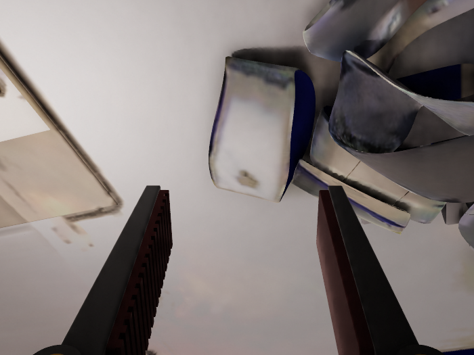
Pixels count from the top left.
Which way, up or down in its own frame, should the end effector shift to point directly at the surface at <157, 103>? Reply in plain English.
In the gripper frame, pointing straight at the surface at <157, 103> requires the gripper to move up.
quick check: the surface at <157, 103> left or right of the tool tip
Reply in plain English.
To reach the surface at <157, 103>, the hand has to go left.
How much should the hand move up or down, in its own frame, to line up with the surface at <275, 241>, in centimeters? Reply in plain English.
The up/down move of the end effector in its own frame that lines it up with the surface at <275, 241> is 9.2 cm down.
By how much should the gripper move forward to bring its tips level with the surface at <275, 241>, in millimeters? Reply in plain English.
The forward offset of the surface at <275, 241> from the gripper's fingertips along the tool axis is 123 mm.
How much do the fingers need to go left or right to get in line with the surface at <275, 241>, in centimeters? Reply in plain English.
The off-center distance of the surface at <275, 241> from the gripper centerline is 1.7 cm to the right.
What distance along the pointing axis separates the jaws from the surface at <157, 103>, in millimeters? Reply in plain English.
In the gripper's forward direction, the gap from the tips to the surface at <157, 103> measures 78 mm.
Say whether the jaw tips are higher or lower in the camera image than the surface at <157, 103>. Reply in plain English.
In the camera image, the jaw tips appear lower than the surface at <157, 103>.
